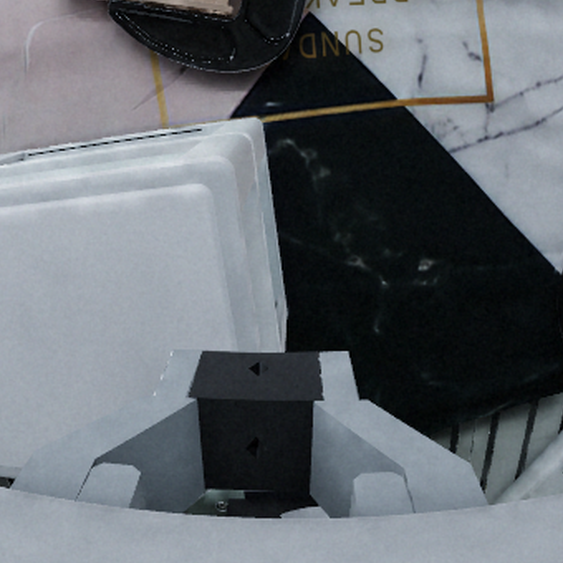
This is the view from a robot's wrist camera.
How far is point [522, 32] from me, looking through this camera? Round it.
That's 14 inches.
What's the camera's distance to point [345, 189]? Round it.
The camera is 16 inches from point [345, 189].
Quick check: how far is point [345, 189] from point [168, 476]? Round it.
14 inches or so.
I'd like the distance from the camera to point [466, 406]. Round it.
The depth is 19 inches.
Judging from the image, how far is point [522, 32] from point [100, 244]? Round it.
That's roughly 14 inches.
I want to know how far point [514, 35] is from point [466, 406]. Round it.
13 inches
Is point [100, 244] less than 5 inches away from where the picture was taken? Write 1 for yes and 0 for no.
0
